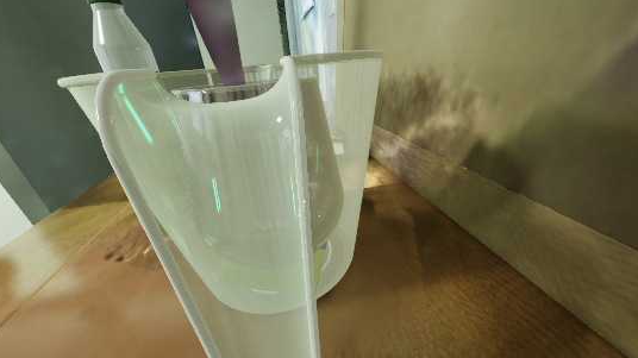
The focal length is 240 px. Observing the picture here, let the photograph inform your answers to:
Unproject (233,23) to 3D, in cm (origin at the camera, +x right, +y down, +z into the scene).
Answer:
(-2.7, -4.9, 7.9)

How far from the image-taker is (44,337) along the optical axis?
4.88 inches

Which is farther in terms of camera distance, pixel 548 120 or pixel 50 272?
pixel 50 272

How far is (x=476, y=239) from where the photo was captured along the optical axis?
0.551ft

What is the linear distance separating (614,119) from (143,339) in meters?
0.239

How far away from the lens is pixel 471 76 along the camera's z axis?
165 millimetres

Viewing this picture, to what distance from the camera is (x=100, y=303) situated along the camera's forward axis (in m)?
0.142

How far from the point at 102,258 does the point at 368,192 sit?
9.31 inches

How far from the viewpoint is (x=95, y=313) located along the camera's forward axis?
13.6 centimetres

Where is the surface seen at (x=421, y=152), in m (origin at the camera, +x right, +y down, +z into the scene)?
(0.097, -0.023, 0.224)

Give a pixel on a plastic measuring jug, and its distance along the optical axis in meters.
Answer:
(235, 215), 0.051 meters

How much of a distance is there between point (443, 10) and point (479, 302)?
0.205m

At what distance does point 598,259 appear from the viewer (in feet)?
0.338

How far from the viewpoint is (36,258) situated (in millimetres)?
188

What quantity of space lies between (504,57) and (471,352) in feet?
0.520

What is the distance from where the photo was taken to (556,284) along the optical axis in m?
0.119

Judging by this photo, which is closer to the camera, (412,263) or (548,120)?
(548,120)

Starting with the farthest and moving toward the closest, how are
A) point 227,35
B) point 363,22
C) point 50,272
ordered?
point 363,22 → point 50,272 → point 227,35
